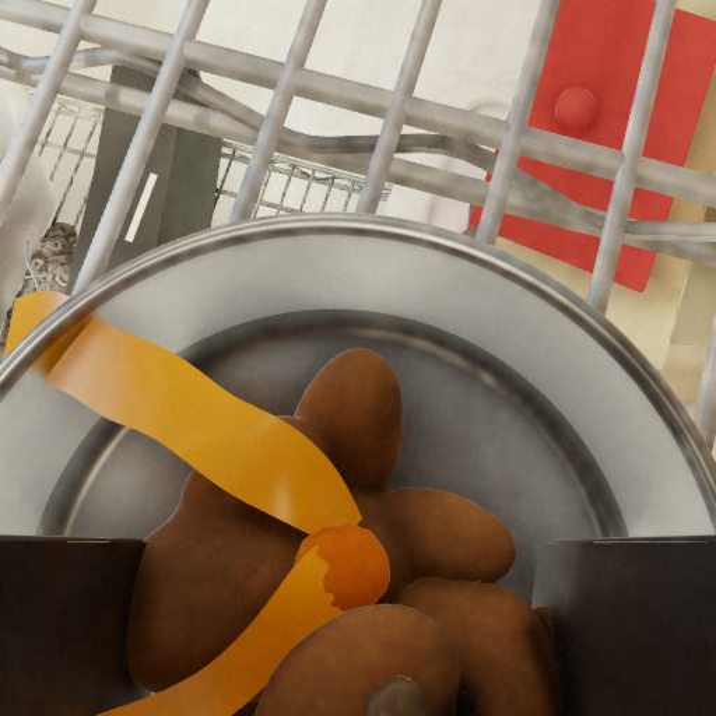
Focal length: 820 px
Camera-wise, the brown bear seen at x=361, y=602 or the point at x=193, y=197, which is closer?
brown bear seen at x=361, y=602
I want to know how far the point at x=389, y=561 is from the camera. Report lengths in mm. Just the number.
92
How far is the point at x=389, y=561 to the brown bear seen at x=361, y=602 (mm)? Just the number.
8
What's the spatial distance between the point at x=372, y=91 and the point at x=487, y=534 (mm)? Just the number.
83
I want to know how far the point at x=120, y=680 is from the point at x=16, y=350. Report lengths in mm. Just the number.
41
Which is at less depth: the point at x=125, y=140 or the point at x=372, y=91?
point at x=372, y=91
Estimate the camera's range to the point at x=487, y=534. Report lengths in mm. Just the number.
93
Please report the distance between the lens and the point at x=120, y=680. Report lengths in mm. Just the number.
83
